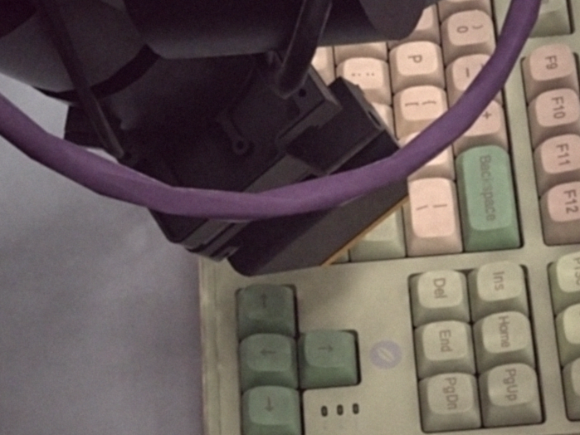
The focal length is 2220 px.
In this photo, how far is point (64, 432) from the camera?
0.728 metres

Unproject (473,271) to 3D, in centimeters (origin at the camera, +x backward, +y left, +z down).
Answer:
(-72.3, -6.0, 1.8)

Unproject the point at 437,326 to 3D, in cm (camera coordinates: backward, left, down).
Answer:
(-71.1, -4.7, 3.5)

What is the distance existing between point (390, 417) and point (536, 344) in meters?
0.054

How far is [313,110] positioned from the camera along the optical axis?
60.1 cm

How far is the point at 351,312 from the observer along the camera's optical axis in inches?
28.46

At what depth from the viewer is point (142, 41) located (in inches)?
22.06

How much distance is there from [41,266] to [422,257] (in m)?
0.133

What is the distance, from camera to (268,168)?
1.979 feet

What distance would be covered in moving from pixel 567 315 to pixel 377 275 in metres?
0.065

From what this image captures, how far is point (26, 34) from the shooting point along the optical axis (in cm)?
52.6

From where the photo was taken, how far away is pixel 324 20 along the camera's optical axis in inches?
19.49

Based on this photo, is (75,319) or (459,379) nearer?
(459,379)

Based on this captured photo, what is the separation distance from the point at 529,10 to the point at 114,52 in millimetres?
112

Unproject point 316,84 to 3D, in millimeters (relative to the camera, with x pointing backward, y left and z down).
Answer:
(-602, -7, -36)

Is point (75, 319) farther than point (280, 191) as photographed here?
Yes

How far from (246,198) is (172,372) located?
0.926 ft

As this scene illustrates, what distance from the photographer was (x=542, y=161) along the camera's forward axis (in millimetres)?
739

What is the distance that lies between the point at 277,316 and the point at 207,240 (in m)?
0.103

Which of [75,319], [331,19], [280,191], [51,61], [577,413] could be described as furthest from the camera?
[75,319]

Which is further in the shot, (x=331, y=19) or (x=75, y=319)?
(x=75, y=319)

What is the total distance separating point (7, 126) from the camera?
1.477ft

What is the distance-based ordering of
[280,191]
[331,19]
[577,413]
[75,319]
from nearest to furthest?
[280,191] < [331,19] < [577,413] < [75,319]
